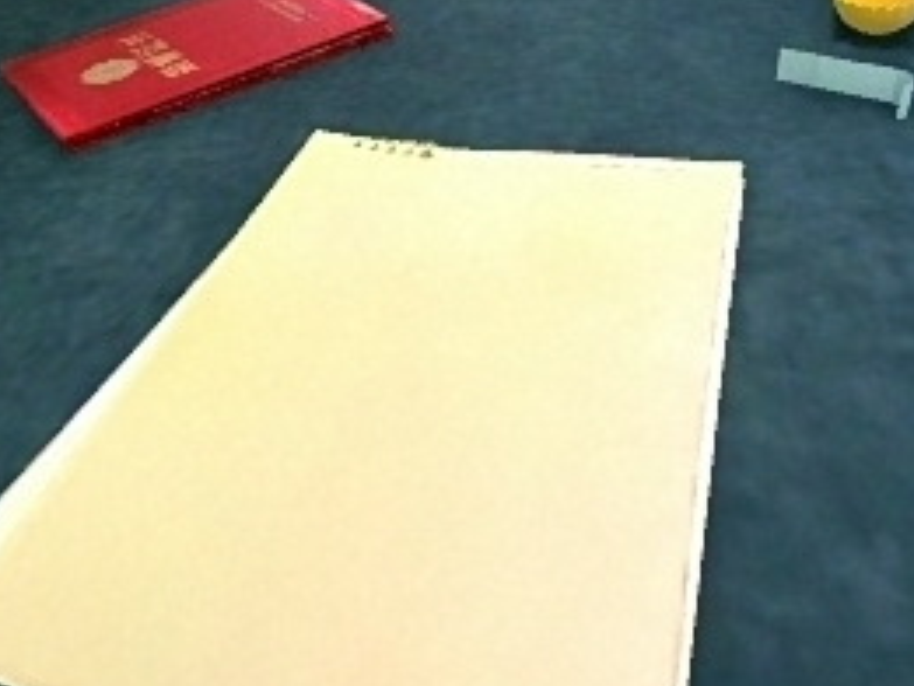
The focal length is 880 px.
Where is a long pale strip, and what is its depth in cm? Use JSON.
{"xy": [898, 85], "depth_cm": 43.0}
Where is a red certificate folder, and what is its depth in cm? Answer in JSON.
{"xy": [320, 19], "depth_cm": 60.5}
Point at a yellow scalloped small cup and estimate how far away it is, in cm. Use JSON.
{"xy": [877, 15], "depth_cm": 47.0}
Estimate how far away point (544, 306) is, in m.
0.344
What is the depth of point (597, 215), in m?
0.384
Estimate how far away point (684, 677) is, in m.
0.238
